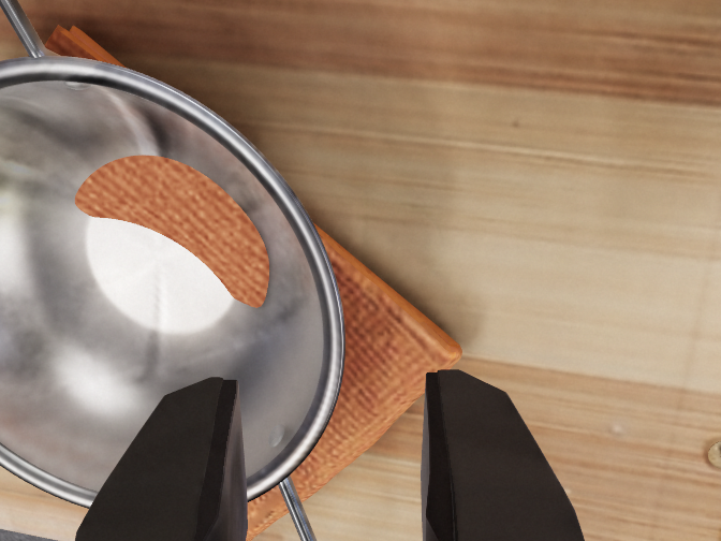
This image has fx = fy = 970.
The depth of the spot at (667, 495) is 0.215m.
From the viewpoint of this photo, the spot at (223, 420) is 0.136m away.
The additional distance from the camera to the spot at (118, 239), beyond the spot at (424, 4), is 0.029m.
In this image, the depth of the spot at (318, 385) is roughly 0.182m.
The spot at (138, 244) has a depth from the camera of 0.208m.
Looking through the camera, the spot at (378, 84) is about 0.189m away.
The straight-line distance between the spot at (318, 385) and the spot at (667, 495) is 0.088m.
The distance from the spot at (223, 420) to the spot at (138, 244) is 0.083m.
